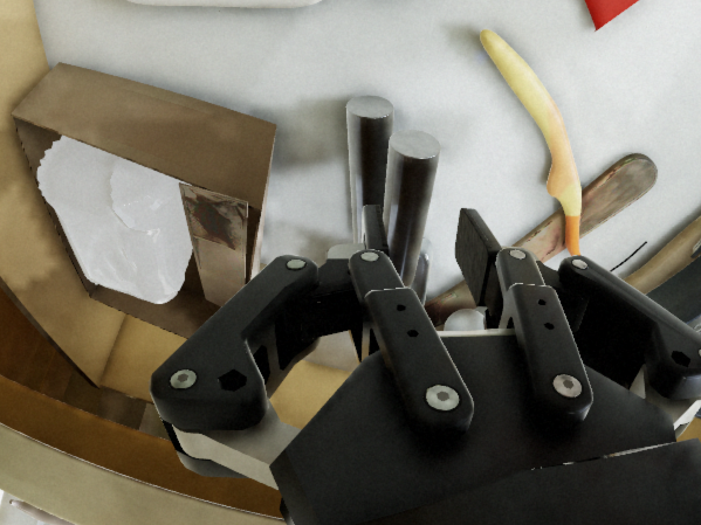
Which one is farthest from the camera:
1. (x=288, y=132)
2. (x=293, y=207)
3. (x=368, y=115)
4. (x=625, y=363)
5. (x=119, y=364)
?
(x=119, y=364)

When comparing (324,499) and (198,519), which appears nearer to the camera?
(324,499)

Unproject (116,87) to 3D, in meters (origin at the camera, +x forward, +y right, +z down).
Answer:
(0.191, -0.121, -0.092)

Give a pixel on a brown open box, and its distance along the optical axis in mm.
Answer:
(179,129), 191 mm

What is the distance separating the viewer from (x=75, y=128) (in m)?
0.175

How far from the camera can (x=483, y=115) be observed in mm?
190

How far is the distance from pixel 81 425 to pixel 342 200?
18.2cm

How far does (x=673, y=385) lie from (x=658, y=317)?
2.2 centimetres

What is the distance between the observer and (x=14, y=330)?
1.185ft

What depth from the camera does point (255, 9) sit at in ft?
0.532

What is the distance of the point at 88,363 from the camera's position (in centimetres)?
35.8

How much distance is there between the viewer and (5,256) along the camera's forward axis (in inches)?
7.86

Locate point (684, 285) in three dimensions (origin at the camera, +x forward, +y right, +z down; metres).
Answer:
(0.228, 0.220, 0.014)

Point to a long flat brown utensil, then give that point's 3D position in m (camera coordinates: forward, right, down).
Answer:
[636,171], at (0.187, 0.146, -0.048)

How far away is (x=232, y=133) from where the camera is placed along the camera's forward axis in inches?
7.78

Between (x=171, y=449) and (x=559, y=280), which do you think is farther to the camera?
(x=171, y=449)

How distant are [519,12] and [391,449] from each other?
0.536 ft

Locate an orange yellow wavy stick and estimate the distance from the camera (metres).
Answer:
(517, 75), 0.159 metres

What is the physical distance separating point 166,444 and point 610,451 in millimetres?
143

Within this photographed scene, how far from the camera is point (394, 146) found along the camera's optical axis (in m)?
0.170
